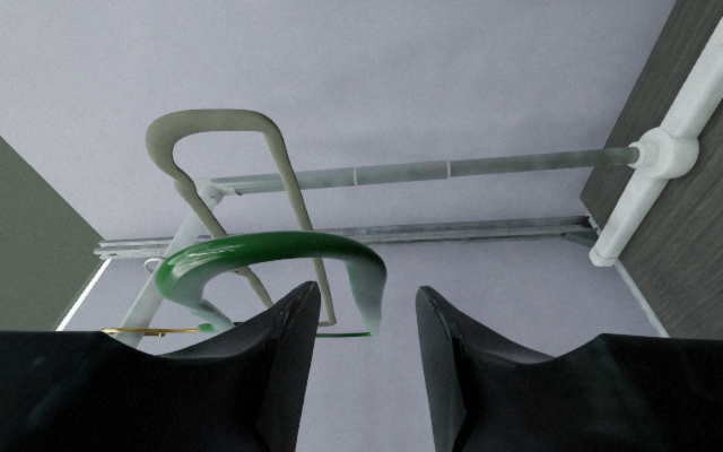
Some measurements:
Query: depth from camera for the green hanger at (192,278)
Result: about 74 millimeters
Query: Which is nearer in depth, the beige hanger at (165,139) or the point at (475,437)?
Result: the point at (475,437)
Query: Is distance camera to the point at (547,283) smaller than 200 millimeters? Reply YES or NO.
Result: NO
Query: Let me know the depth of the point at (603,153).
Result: about 369 millimeters
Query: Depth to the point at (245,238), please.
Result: about 62 millimeters
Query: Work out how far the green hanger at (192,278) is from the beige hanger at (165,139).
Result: about 131 millimeters
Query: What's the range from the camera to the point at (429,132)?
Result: about 487 millimeters
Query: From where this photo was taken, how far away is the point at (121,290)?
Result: about 634 millimeters
